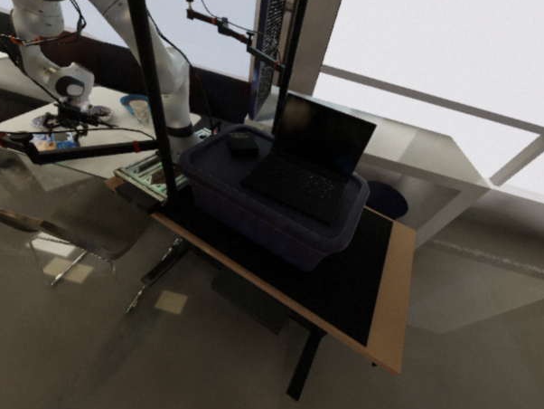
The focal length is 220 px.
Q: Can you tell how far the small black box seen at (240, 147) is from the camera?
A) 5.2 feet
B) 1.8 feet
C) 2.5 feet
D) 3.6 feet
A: C) 2.5 feet
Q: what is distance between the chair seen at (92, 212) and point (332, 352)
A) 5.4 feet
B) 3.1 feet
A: A) 5.4 feet
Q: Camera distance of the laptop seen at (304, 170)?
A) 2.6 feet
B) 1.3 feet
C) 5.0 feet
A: A) 2.6 feet
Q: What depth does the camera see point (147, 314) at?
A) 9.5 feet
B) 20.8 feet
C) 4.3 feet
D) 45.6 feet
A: C) 4.3 feet
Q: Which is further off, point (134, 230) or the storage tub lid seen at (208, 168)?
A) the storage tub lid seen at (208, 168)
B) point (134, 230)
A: B) point (134, 230)
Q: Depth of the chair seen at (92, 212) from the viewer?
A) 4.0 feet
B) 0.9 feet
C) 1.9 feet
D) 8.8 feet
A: A) 4.0 feet
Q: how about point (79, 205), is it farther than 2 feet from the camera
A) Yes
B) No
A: A) Yes
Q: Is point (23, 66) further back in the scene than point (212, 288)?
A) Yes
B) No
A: B) No
